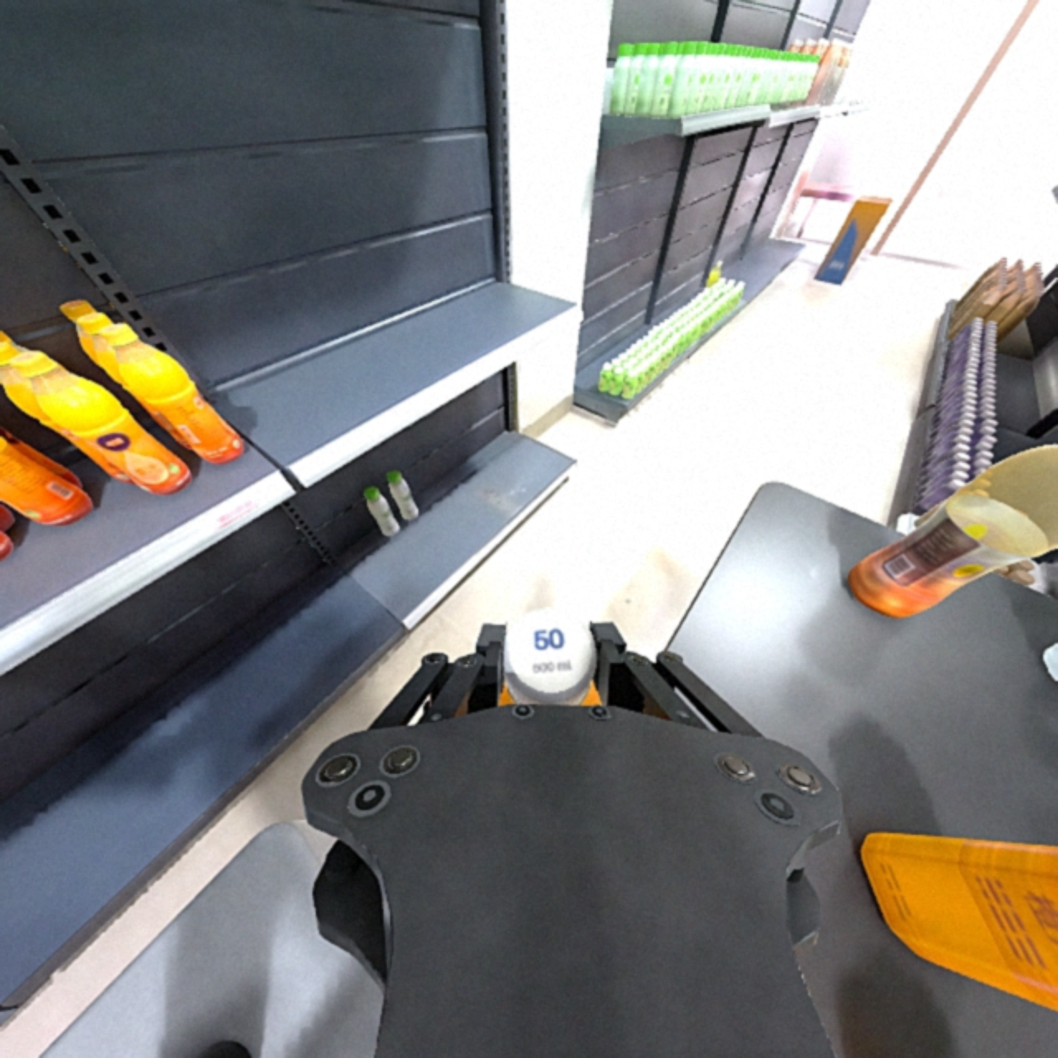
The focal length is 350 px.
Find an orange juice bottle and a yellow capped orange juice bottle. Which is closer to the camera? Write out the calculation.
Orange juice bottle: pixel (924, 895), depth ≈ 21.4 cm
Yellow capped orange juice bottle: pixel (181, 399), depth ≈ 50.7 cm
Compare the depths: 21.4 < 50.7
Answer: orange juice bottle
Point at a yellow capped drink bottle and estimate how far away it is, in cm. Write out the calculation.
Location: (948, 551)
Edges: (946, 500), (981, 576)
Apparent size = √((981 − 946)² + (576 − 500)²) = 84 px
Physical size ≈ 7.1 cm
Depth = focal length × physical size / apparent size = 350 × 7.1 / 84 = 29.6 cm
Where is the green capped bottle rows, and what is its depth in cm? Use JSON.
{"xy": [731, 81], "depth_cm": 116.9}
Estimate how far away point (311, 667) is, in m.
0.961
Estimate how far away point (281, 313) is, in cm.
72.7
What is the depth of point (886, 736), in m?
0.310
